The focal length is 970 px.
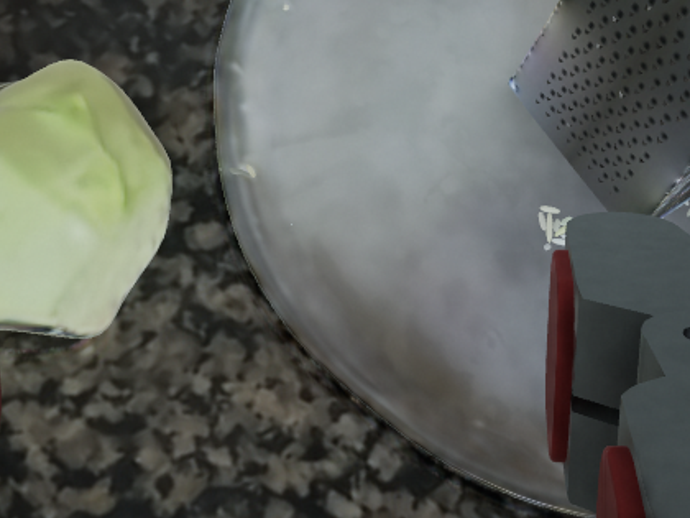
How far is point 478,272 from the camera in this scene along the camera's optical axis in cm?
41.6

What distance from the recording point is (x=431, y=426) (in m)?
0.388

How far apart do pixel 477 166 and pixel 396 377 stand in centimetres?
10.0

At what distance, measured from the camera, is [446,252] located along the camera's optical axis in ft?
1.370

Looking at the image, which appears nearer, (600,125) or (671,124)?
(671,124)

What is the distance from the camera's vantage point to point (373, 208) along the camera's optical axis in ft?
1.381

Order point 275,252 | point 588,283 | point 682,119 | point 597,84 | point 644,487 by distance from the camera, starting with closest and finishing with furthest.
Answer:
1. point 644,487
2. point 588,283
3. point 682,119
4. point 597,84
5. point 275,252

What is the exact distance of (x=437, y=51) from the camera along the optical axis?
43.8 cm

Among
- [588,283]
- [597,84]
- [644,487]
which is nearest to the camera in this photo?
[644,487]

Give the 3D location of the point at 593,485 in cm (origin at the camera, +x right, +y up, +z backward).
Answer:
(3.7, -3.4, -14.8)

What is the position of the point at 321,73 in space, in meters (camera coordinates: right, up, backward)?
(-0.011, 0.084, -0.434)

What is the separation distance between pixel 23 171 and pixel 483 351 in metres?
0.198

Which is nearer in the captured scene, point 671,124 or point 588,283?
point 588,283

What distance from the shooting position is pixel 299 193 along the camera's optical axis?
42.1 centimetres

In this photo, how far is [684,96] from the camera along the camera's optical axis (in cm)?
32.9

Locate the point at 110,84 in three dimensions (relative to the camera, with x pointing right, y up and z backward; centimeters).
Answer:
(-8.9, 6.6, -36.5)

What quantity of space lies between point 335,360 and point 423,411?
0.041 metres

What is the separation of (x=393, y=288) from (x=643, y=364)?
289 millimetres

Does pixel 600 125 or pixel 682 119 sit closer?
pixel 682 119

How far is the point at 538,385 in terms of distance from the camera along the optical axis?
0.406 metres

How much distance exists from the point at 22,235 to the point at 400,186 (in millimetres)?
165

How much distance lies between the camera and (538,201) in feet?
1.391

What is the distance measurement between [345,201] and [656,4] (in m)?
0.157
